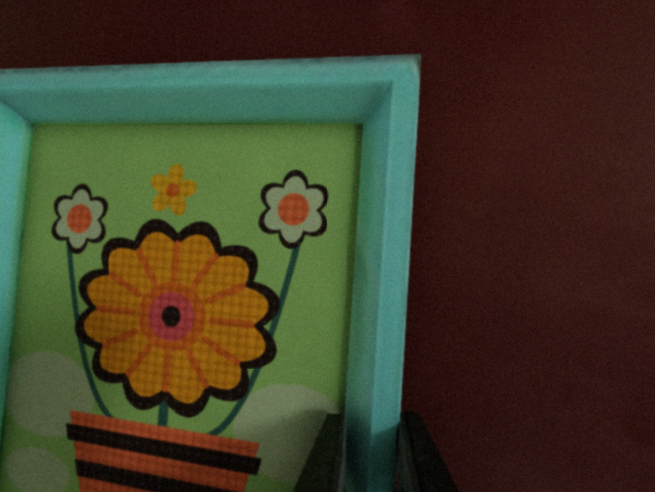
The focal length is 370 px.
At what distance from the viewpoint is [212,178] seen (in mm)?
110

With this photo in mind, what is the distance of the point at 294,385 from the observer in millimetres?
103

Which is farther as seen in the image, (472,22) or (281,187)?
(472,22)

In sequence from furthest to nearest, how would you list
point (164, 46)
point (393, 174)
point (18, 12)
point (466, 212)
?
point (18, 12) > point (164, 46) > point (466, 212) > point (393, 174)

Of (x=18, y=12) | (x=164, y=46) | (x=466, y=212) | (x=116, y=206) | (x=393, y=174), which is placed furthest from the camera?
(x=18, y=12)

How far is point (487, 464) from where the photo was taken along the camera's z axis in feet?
0.444

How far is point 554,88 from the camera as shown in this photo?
13.5 cm

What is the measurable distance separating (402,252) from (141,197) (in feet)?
0.265

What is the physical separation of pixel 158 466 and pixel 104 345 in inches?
1.54

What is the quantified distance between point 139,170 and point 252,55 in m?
0.082

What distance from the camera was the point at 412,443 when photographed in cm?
8.0

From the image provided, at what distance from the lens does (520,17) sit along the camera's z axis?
0.139 m

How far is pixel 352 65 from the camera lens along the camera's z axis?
92mm

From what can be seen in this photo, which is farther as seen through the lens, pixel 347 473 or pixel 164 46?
pixel 164 46

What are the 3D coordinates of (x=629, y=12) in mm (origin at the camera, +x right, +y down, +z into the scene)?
(111, -85, 130)

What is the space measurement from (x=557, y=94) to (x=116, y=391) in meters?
0.181

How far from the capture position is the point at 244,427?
0.348 ft

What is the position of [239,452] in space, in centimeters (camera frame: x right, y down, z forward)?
(-2.4, 5.7, 10.6)

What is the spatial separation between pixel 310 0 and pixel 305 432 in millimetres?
167

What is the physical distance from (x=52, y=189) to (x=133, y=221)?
3.2cm

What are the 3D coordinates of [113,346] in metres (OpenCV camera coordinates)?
(-0.064, 0.030, 0.116)

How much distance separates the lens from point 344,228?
0.331 ft

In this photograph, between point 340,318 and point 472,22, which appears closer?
point 340,318
